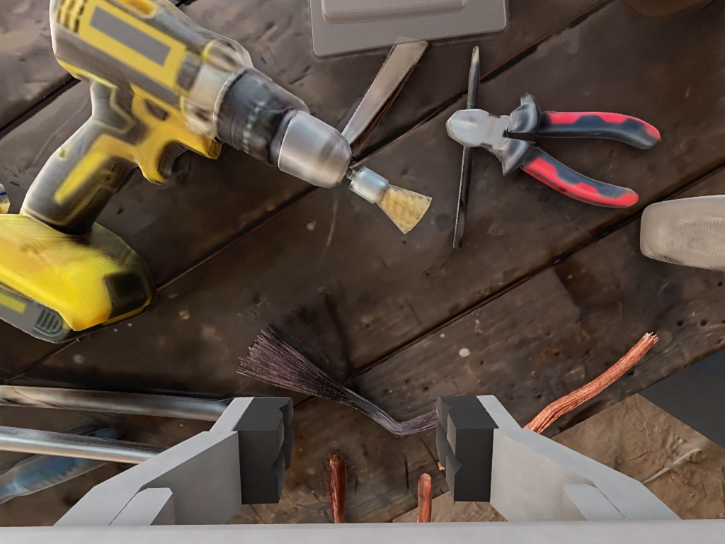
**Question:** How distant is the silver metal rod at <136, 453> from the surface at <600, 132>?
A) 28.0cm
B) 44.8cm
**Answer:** B)

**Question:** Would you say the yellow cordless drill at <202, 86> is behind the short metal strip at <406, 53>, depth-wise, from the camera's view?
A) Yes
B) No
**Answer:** B)

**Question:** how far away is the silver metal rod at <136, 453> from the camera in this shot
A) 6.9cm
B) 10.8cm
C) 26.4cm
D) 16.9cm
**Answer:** C)

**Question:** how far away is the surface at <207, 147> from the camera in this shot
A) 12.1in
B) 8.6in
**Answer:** B)

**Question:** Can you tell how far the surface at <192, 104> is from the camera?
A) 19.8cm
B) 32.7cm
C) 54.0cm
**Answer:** A)

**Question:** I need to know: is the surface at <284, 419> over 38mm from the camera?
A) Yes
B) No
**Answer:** A)

